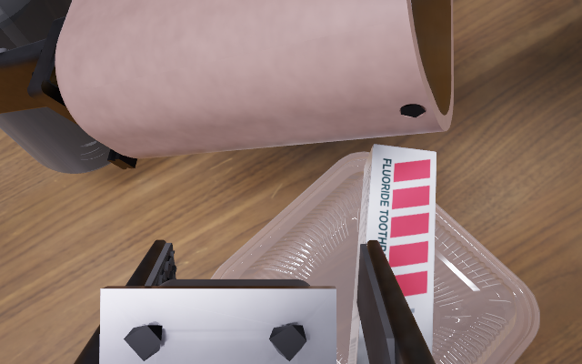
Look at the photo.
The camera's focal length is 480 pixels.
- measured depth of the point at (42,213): 13.6 in.
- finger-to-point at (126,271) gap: 7.7 in.
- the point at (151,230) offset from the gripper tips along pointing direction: 6.3 in.
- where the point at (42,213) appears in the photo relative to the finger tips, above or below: Above.
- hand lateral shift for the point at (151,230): Left: 3.6 in.
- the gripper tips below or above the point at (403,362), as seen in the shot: Above.
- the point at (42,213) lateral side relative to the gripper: Left.
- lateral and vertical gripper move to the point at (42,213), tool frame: Left: 6.7 in, then down: 2.2 in.
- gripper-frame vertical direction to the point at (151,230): Down.
